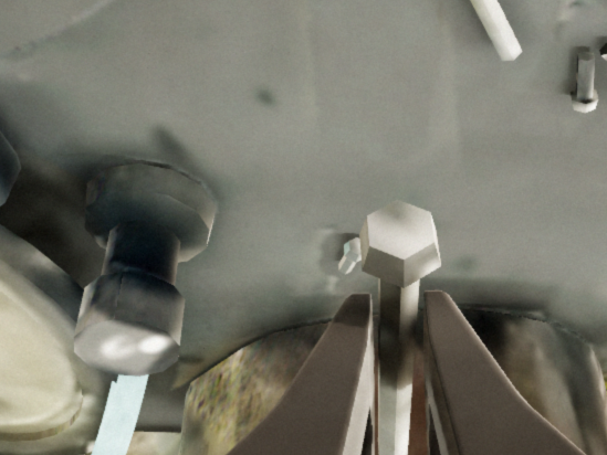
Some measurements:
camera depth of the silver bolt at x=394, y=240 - 90 mm
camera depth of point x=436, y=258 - 91 mm
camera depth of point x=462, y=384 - 82 mm
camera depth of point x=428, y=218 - 91 mm
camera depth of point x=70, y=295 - 200 mm
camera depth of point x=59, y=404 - 244 mm
